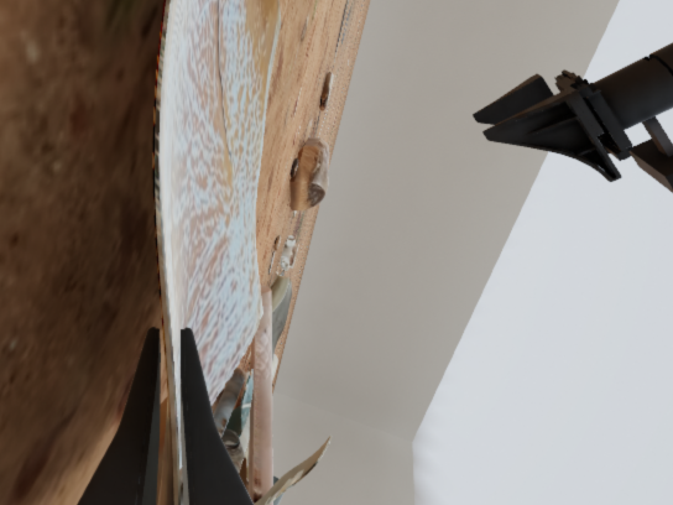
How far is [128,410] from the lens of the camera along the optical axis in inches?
4.01

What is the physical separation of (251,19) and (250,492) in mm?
747

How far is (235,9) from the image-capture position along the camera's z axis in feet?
0.70

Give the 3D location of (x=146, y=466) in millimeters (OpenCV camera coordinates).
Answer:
(-41, 42, 96)

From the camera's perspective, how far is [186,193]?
6.00 inches

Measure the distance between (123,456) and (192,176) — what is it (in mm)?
97

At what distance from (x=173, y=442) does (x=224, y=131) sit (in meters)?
0.16

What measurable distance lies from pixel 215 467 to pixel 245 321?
0.14 meters

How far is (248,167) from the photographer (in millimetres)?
256

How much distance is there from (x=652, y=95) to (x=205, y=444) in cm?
60.0

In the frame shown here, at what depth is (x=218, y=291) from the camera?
210 millimetres

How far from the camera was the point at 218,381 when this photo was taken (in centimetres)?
21.3

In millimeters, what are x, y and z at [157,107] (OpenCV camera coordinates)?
(-35, -27, 81)

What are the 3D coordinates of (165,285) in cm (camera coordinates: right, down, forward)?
(-3.4, 0.6, 8.5)

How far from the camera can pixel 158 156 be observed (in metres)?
0.08

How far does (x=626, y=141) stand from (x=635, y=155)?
0.259 feet

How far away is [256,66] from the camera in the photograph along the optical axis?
255 mm

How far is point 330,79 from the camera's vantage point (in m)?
1.07
